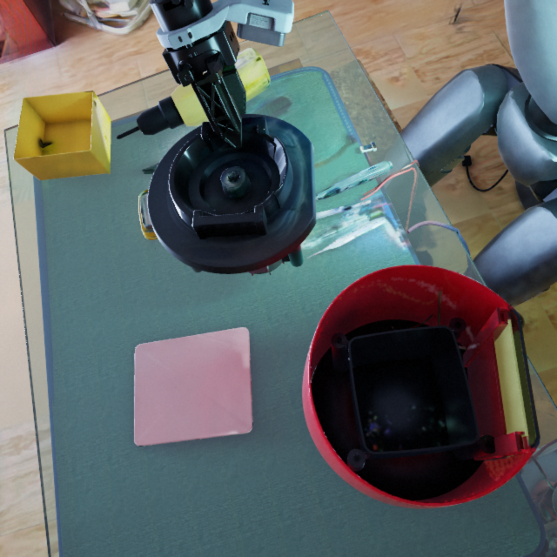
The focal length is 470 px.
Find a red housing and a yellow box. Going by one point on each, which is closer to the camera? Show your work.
Red housing: pixel (416, 290), depth ≈ 45.1 cm
Yellow box: pixel (75, 136), depth ≈ 74.8 cm
Comparison: 45.1 < 74.8
Closer to the camera: red housing
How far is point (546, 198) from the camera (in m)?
0.626
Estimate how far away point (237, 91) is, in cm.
48.6
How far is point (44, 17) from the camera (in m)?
1.854
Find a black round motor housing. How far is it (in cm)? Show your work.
Location: (205, 195)
Edges: (147, 194), (315, 194)
Size in pixels = 315 - 147 = 168 px
Physical size ≈ 16.7 cm
Distance = focal length × physical size / size in pixels = 470 × 16.7 / 168 = 46.7 cm
